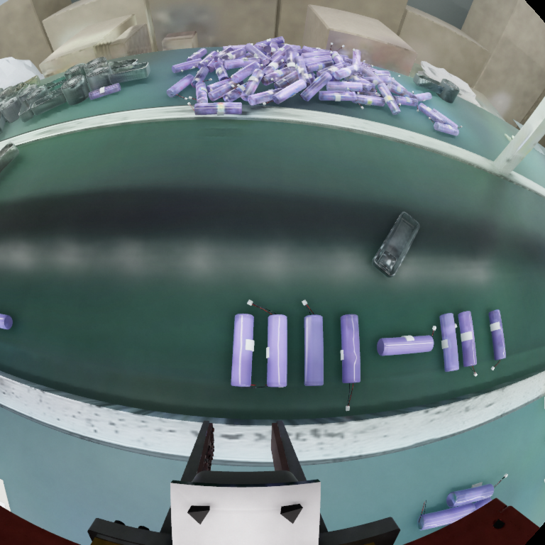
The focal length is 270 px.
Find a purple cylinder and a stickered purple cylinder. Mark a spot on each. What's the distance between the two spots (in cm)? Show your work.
Purple cylinder: at (246, 343), depth ≈ 23.6 cm
Stickered purple cylinder: at (353, 353), depth ≈ 23.3 cm
Offset in the image plane ≈ 10.2 cm
Depth offset = 23.6 - 23.3 = 0.3 cm
Straight-line distance = sqrt(offset in the image plane^2 + depth offset^2) = sqrt(10.2^2 + 0.3^2) = 10.2 cm
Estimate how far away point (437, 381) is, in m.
0.235
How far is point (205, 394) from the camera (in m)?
0.236
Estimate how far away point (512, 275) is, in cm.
28.6
